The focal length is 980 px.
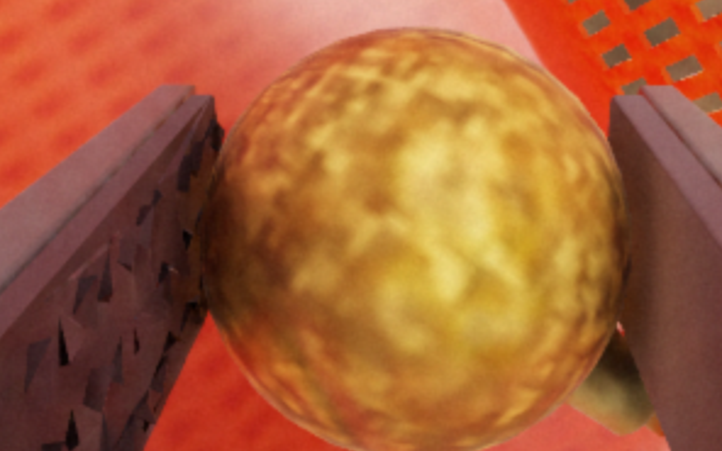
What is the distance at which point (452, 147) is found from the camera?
72 mm

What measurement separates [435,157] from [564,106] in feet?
0.05

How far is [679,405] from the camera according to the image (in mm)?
68

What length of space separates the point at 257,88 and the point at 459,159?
0.408 feet

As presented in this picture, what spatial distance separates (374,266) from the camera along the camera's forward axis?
0.07 meters

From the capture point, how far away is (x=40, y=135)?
192 mm

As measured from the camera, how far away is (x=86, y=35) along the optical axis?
0.627 feet

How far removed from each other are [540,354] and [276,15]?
0.425 feet

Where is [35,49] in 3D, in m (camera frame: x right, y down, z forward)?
(-0.062, -0.034, 0.191)

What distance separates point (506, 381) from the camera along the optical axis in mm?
75

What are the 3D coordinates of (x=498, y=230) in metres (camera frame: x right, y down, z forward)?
(0.010, 0.000, 0.071)

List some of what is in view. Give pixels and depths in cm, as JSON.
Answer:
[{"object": "mottled gold ornament", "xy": [452, 196], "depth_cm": 7.1}]

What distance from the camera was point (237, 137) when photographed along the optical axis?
82mm

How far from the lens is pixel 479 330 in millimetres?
72

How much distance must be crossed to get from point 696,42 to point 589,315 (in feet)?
0.29
